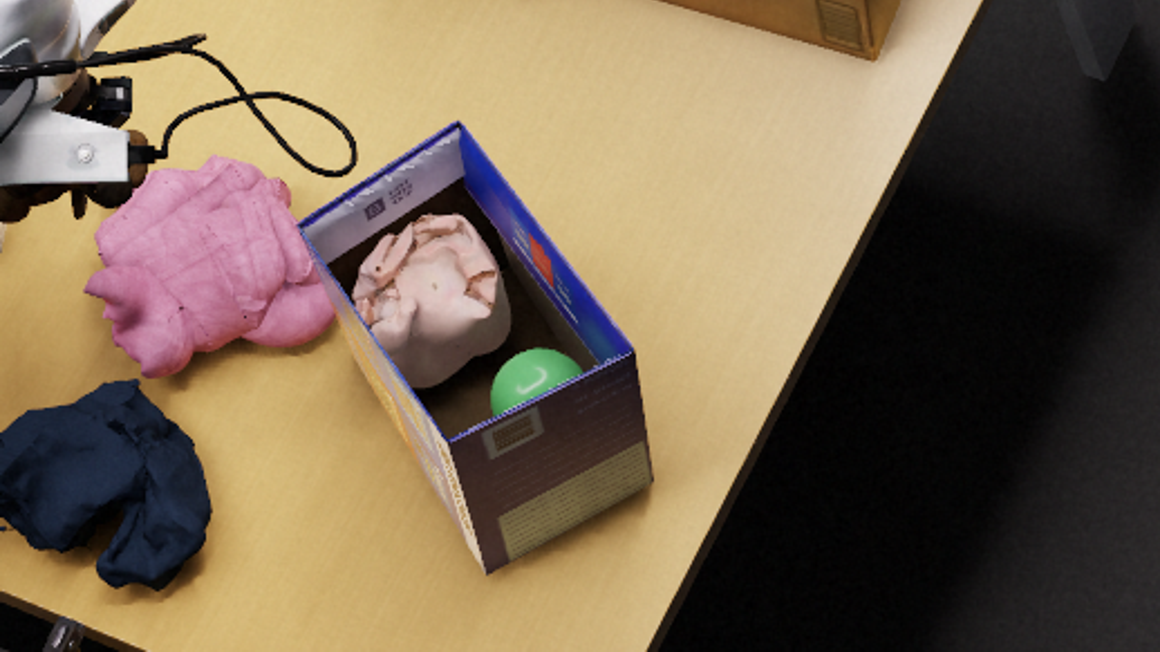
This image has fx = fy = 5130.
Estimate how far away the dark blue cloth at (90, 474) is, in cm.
435.3
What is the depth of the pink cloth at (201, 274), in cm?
421.5
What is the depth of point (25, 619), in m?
4.950
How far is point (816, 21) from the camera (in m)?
4.315
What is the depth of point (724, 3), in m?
4.349
